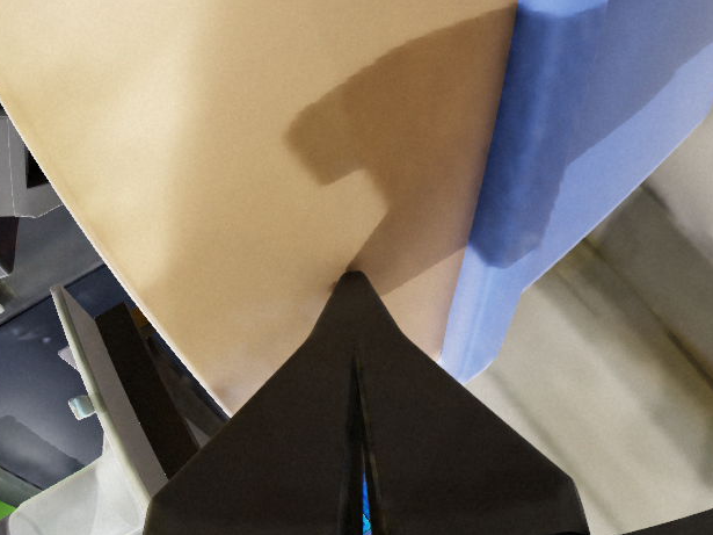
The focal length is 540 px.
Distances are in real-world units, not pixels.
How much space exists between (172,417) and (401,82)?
0.278m

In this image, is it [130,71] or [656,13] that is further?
[656,13]

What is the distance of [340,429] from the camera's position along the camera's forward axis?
60mm

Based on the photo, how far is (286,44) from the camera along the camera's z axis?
6.2 centimetres

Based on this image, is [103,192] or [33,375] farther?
[33,375]

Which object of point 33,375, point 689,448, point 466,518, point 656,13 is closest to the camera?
point 466,518

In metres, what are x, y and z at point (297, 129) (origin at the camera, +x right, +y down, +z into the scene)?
(-0.008, -0.020, 0.075)

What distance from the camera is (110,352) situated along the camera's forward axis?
322mm

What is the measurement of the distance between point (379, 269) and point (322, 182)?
4.0 centimetres

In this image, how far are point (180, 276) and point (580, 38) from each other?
0.266 feet

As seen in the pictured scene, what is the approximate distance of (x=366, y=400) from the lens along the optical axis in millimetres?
66

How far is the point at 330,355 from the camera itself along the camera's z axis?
7.8 centimetres

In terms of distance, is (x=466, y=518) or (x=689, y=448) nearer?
(x=466, y=518)

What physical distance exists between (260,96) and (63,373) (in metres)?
0.625

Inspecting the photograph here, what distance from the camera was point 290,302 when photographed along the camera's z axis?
0.110 metres

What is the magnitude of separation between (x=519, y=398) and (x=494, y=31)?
0.763 m

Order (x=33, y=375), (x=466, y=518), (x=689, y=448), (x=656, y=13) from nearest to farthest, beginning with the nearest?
(x=466, y=518), (x=656, y=13), (x=689, y=448), (x=33, y=375)

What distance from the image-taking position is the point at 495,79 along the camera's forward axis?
0.309 feet

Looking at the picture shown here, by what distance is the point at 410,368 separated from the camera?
73 millimetres

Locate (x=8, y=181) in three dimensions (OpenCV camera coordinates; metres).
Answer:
(-0.106, -0.025, 0.139)

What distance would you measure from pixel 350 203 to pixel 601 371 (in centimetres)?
54.8

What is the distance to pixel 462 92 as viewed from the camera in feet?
0.299

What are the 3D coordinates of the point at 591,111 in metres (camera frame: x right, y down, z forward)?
(0.072, -0.046, 0.147)
